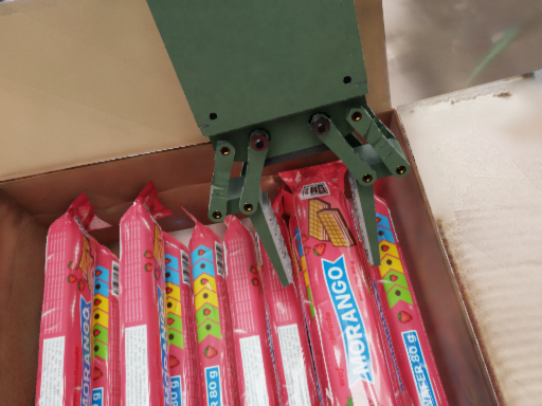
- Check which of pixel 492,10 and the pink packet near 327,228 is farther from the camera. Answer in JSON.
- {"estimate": "pixel 492,10"}
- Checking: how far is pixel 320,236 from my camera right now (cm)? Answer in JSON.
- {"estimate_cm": 38.5}
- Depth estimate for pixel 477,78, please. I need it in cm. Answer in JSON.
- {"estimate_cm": 165.1}
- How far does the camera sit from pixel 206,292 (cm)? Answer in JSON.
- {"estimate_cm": 40.4}
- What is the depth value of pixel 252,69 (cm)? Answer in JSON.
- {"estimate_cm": 25.4}
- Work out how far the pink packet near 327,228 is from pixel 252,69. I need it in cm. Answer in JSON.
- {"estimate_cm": 16.7}
